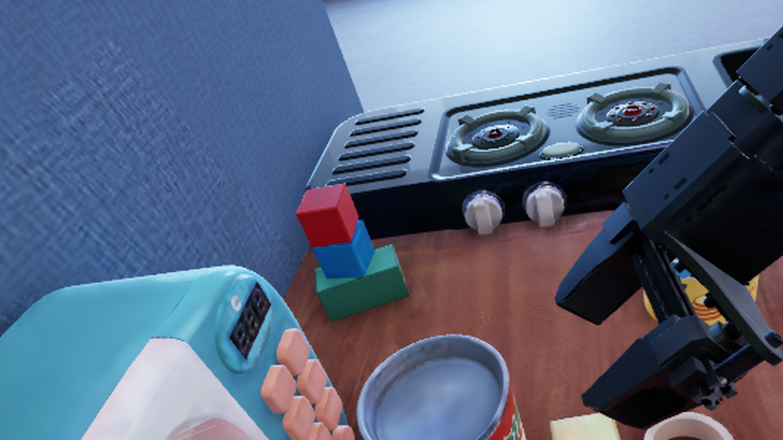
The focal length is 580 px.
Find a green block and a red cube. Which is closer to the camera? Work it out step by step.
Green block: pixel (352, 293), depth ≈ 41.6 cm
Red cube: pixel (328, 209), depth ≈ 37.6 cm
Comparison: 37.6 < 41.6
Closer: red cube
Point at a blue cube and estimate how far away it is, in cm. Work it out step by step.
Position in the image: (343, 259)
Endpoints: (320, 268), (372, 243)
Span in the image = √((372 − 320)² + (268 − 243)²) = 58 px
Real span ≈ 4.1 cm
Distance from the camera = focal length × real span ÷ span in the image = 580 × 4.1 ÷ 58 = 41.0 cm
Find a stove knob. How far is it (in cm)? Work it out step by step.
Position in the image: (543, 206)
Endpoints: (525, 207), (563, 207)
Span in the image = 563 − 525 = 38 px
Real span ≈ 2.9 cm
Distance from the camera = focal length × real span ÷ span in the image = 580 × 2.9 ÷ 38 = 44.3 cm
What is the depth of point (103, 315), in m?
0.223
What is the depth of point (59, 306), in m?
0.238
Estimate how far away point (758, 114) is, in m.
0.164
